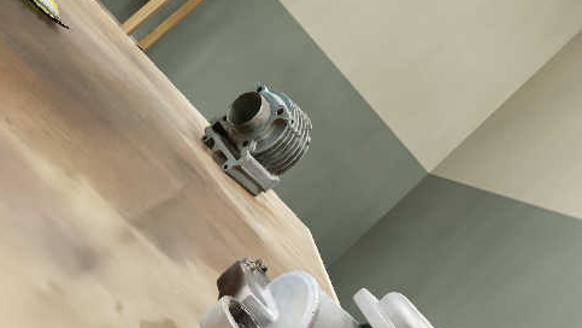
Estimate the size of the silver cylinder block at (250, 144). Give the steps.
Actual size ~ 13.1 cm
Edge pixels: (223, 172), (293, 102)
Size in pixels = sqrt((293 - 223)**2 + (172 - 102)**2) = 99 px
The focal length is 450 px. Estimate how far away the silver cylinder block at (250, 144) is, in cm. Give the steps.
Distance = focal length * actual size / size in pixels = 450 * 13.1 / 99 = 59.5 cm
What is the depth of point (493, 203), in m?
1.706
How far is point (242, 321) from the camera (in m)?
0.137
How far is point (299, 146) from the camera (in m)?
0.618
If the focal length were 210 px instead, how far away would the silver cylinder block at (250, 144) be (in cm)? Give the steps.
Distance = focal length * actual size / size in pixels = 210 * 13.1 / 99 = 27.8 cm
